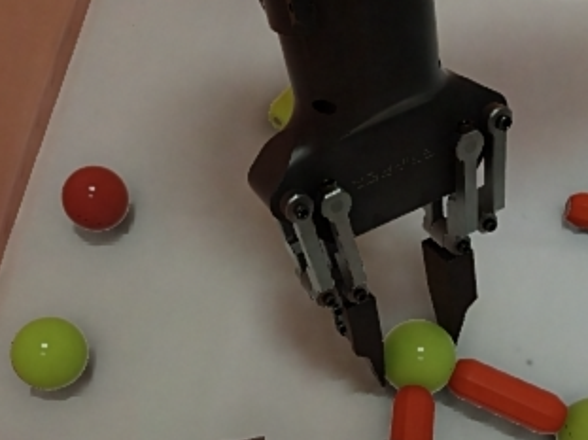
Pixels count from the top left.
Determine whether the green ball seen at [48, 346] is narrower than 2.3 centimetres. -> Nope
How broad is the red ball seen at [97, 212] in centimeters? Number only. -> 3.4
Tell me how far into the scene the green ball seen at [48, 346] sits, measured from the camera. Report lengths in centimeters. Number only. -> 28.4
